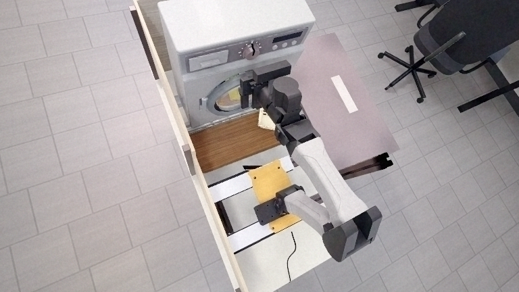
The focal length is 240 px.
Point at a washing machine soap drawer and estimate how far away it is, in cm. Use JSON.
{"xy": [203, 62], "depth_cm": 60.2}
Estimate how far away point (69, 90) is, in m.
1.770
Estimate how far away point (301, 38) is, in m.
0.703
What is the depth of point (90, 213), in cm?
158.0
